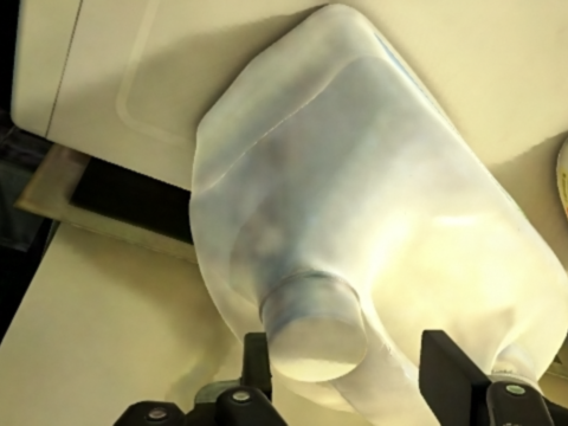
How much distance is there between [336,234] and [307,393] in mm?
139

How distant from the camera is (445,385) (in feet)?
0.477

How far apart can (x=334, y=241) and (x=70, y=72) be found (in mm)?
272

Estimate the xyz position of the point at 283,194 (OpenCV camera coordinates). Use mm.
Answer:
(0, -8, 214)

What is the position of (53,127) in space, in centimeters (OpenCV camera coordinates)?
(-17.8, -6.6, 39.1)

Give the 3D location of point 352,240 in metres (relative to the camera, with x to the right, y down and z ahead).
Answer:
(0.026, 0.011, 0.197)

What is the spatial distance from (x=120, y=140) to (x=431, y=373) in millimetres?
318

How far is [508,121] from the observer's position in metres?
0.420

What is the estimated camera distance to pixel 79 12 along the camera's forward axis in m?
0.345

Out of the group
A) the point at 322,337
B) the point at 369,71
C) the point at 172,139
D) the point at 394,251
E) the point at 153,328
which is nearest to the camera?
the point at 322,337

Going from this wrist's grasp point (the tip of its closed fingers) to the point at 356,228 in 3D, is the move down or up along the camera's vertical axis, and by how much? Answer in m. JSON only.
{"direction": "up", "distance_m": 0.040}

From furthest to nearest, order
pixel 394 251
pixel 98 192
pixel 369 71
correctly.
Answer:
pixel 98 192
pixel 369 71
pixel 394 251

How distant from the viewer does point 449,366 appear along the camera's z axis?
0.143m

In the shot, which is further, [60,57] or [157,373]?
[157,373]

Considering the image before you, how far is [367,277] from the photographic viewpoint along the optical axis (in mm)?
203

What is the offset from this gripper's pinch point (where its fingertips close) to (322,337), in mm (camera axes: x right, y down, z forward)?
(-6, -5, 1)

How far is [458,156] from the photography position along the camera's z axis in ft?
0.754

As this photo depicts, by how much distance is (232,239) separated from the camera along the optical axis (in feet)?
0.770

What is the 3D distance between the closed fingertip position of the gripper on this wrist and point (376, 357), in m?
0.032

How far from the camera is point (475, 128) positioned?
421mm

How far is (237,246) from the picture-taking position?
0.226m

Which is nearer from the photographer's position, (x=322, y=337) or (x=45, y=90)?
(x=322, y=337)

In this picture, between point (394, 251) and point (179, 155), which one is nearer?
point (394, 251)

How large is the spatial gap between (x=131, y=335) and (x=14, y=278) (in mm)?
387

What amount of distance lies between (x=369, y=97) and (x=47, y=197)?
0.383m

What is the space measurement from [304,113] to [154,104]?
0.181m

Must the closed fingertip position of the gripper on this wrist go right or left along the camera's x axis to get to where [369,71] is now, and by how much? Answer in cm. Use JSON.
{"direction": "right", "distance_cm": 2.3}
